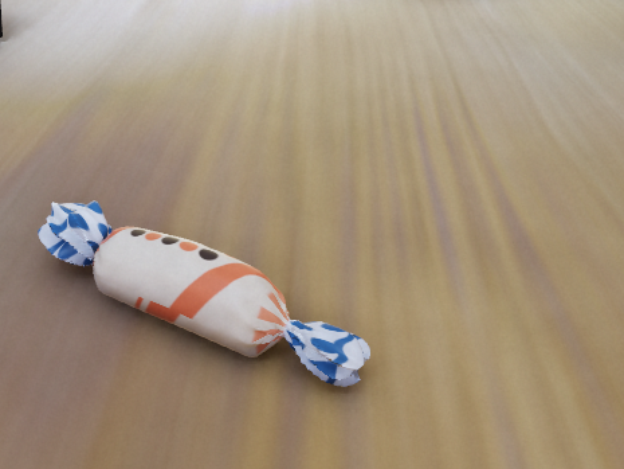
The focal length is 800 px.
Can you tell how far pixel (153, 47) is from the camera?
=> Somewhere near 29.6 centimetres.
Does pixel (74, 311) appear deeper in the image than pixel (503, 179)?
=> No
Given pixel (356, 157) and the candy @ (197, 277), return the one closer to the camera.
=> Should be the candy @ (197, 277).
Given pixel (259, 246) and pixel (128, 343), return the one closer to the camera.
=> I'd say pixel (128, 343).
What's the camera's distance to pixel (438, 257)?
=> It's roughly 18.9 centimetres from the lens.
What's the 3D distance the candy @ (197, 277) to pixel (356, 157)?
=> It comes to 10.2 centimetres.
